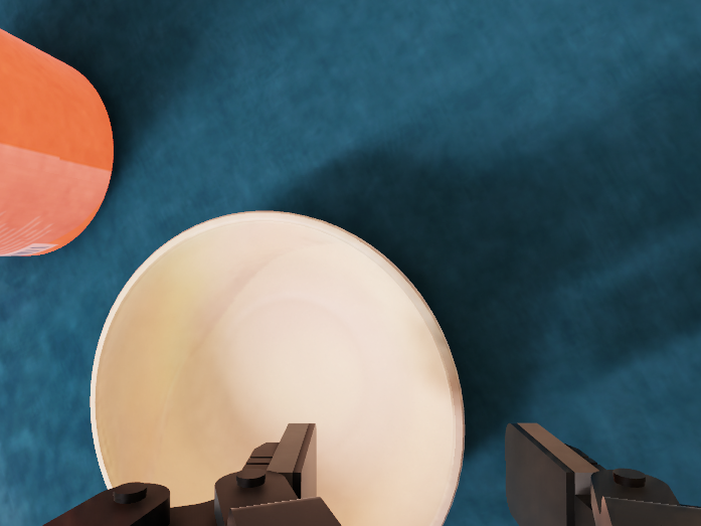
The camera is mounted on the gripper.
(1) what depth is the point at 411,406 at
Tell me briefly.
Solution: 178 mm or so.
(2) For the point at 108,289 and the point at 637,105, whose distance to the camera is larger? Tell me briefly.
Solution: Looks like the point at 108,289.
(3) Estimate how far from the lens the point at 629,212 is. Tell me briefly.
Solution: I'd say 176 mm.
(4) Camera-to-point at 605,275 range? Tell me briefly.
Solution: The camera is 178 mm from the point at 605,275.
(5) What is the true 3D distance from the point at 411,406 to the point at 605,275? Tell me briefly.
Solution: The distance is about 77 mm.
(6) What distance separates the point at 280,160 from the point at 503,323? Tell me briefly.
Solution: 103 mm or so.
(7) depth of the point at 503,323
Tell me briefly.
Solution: Around 186 mm.
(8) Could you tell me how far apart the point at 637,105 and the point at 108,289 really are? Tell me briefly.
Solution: Somewhere around 213 mm.
